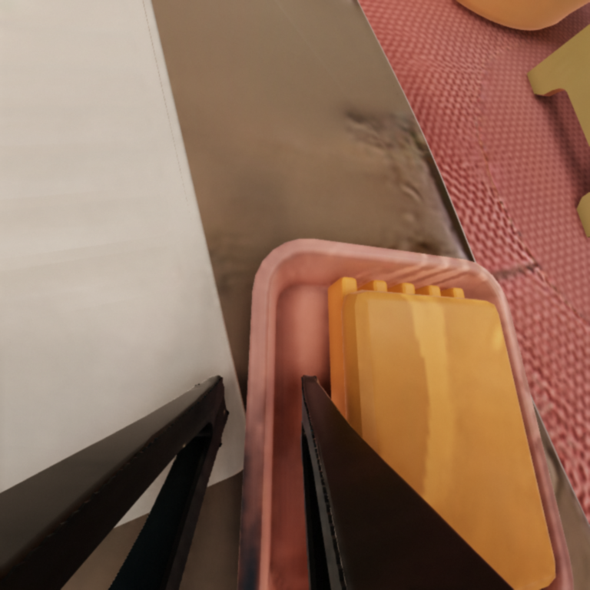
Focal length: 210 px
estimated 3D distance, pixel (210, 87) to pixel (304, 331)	0.14 meters
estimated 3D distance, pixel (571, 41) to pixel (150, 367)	0.44 meters
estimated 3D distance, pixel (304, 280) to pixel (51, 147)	0.12 meters
